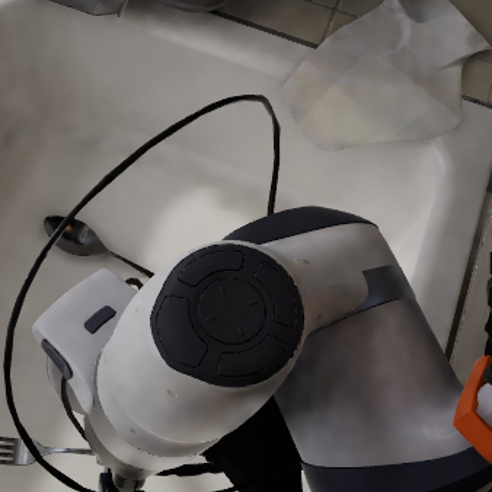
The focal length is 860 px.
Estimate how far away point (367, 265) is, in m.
0.459
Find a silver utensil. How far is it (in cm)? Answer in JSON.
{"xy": [80, 246], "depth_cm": 87.0}
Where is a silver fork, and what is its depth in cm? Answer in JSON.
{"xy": [24, 459], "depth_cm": 70.7}
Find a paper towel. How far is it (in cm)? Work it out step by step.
Location: (338, 106)
Opposite edges: (339, 28), (439, 135)
Size in pixels = √((439 − 339)² + (135 − 28)²) = 146 px
True size ≈ 12.8 cm
Distance = focal length × true size ÷ size in pixels = 860 × 12.8 ÷ 146 = 75.4 cm
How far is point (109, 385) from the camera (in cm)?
48.2
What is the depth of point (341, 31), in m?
0.757
